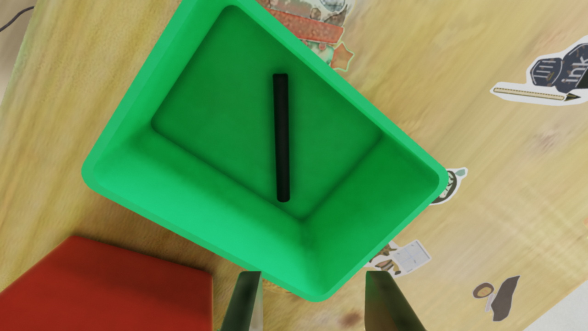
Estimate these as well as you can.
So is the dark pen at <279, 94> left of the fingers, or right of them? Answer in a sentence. Compared with the jaws, the dark pen at <279, 94> is off to the left.
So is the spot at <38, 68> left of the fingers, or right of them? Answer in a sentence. Compared with the jaws, the spot at <38, 68> is off to the left.
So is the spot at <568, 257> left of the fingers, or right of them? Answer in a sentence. Compared with the jaws, the spot at <568, 257> is off to the right.
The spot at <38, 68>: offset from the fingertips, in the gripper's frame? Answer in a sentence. In the tool frame, the offset from the fingertips to the spot at <38, 68> is 15.4 cm left, 8.8 cm up and 9.0 cm forward.
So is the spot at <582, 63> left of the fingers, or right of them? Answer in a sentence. Compared with the jaws, the spot at <582, 63> is off to the right.
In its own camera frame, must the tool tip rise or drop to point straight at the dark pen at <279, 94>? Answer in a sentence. Per the wrist feed, pointing the jaws at the dark pen at <279, 94> needs a move up.
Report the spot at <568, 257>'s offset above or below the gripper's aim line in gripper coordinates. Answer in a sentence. The up/down move of the end effector in its own frame that lines it up with the spot at <568, 257> is 7.1 cm down.
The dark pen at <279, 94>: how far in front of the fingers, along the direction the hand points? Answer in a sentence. Along the gripper's pointing direction, the dark pen at <279, 94> lies ahead of the fingertips by 9.6 cm.
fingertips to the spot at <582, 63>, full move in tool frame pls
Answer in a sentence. Using the gripper's own axes, the move from the fingertips to the spot at <582, 63> is 19.2 cm right, 9.7 cm up and 12.5 cm forward.
